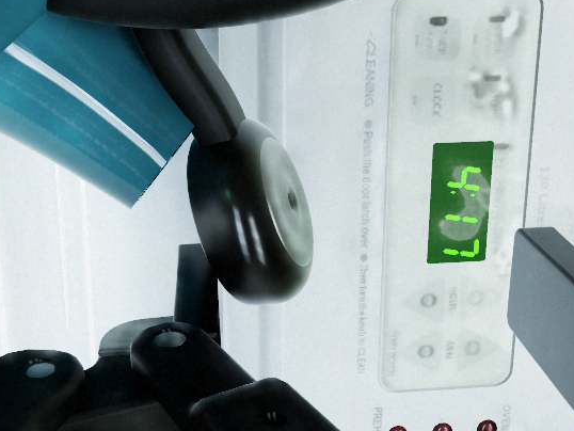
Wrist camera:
the spot at pixel 207,63 z distance from camera = 15.6 centimetres
sensor-to-spot at pixel 2,300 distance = 33.8 centimetres
measured depth of the spot at pixel 220,26 = 14.1 centimetres
depth to the spot at pixel 35,11 = 13.9 centimetres
the spot at pixel 11,420 or the spot at pixel 421,169 in front = The spot at pixel 11,420
the spot at pixel 459,79 / the spot at pixel 207,63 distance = 16.0 centimetres
